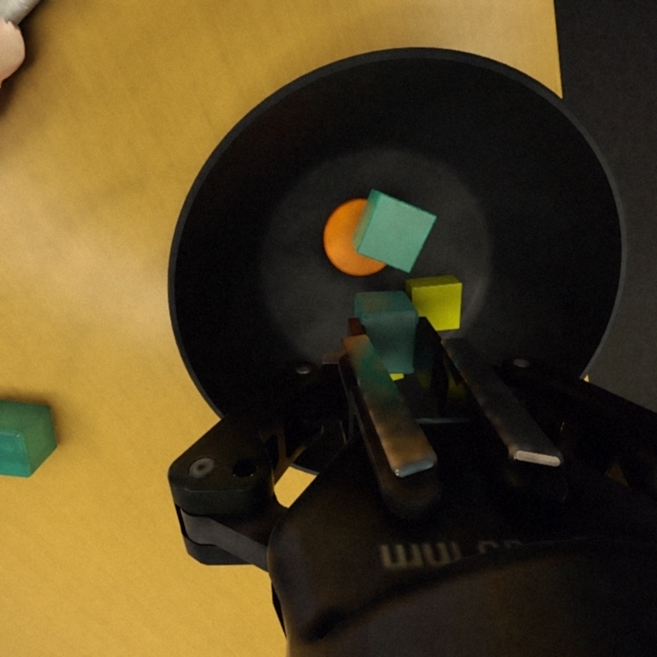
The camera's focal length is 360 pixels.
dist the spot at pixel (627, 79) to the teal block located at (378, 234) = 136.7 centimetres.
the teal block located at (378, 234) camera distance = 15.2 centimetres.
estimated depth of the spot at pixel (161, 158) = 17.5 centimetres.
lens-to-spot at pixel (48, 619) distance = 33.6 centimetres.
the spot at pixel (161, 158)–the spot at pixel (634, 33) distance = 140.6 centimetres.
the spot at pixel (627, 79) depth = 101.5 centimetres.
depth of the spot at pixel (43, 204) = 18.2 centimetres.
